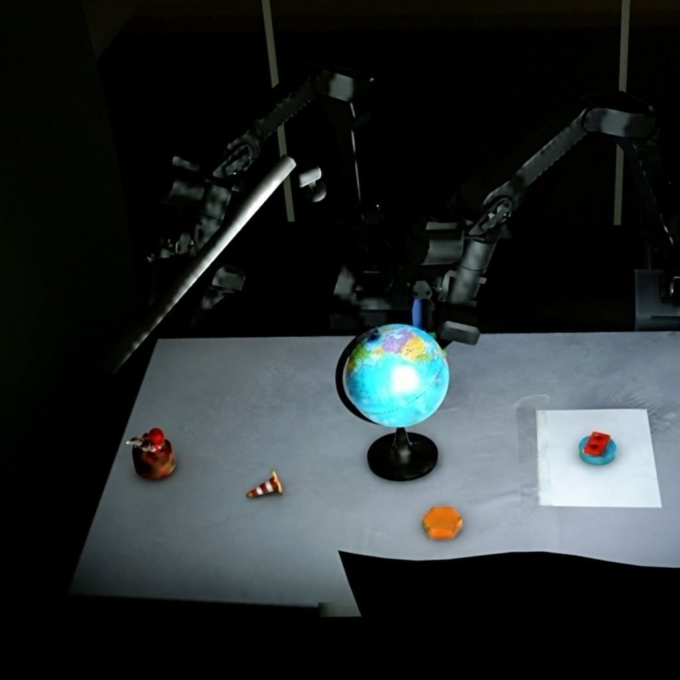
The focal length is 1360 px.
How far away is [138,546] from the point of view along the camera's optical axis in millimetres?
1823

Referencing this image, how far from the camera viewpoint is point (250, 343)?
219.8 cm

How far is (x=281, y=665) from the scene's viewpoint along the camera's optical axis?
1770mm

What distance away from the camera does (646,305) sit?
7.214ft

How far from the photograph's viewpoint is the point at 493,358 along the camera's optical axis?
2109 mm

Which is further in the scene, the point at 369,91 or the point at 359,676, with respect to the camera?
the point at 369,91

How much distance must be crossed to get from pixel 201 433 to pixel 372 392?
34.1 cm

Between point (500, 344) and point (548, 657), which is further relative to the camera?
point (500, 344)

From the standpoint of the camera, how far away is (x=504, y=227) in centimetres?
193.9

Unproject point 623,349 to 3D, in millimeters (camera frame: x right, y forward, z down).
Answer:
(437, 2102, 15)

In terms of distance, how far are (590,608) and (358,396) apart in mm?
498

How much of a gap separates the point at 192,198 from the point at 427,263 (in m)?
0.339

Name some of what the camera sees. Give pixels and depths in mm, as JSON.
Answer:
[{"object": "chocolate cake", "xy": [160, 453], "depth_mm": 1919}, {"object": "blue round block", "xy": [607, 457], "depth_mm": 1875}, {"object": "globe", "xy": [413, 384], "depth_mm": 1780}, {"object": "orange hexagonal block", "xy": [446, 519], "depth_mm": 1794}]

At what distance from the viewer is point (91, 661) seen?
5.973ft

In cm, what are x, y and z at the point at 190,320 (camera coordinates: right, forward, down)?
(-21.2, 193.9, -2.8)

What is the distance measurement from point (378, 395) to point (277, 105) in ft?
1.531

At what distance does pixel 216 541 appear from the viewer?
1.818 metres
